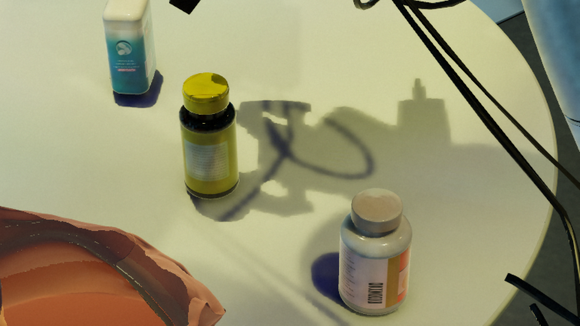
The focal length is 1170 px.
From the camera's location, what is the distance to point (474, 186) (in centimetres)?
106.1

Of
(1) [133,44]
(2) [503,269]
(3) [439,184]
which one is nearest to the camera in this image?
(2) [503,269]

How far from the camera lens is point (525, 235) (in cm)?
101.0

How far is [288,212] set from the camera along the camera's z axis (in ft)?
3.40

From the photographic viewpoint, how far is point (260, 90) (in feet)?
3.88

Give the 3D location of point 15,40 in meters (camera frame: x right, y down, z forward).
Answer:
(-0.295, -0.132, 1.258)

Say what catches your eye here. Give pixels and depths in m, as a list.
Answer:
- small white pill bottle (387, 272): 0.905 m
- yellow bottle (214, 151): 1.014 m

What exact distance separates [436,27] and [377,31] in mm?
65

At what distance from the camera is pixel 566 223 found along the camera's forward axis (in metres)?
0.67

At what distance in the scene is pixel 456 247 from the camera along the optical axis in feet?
3.28

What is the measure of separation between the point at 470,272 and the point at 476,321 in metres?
0.06

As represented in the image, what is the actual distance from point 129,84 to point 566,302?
149.1 cm

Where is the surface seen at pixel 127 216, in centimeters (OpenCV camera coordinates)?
(-14.4, 4.7, 103.5)

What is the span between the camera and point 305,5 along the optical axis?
1.31 m

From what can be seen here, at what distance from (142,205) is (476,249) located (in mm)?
297

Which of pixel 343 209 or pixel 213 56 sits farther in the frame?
pixel 213 56

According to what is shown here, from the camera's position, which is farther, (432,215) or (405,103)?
(405,103)

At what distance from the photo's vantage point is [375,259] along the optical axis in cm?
89.5
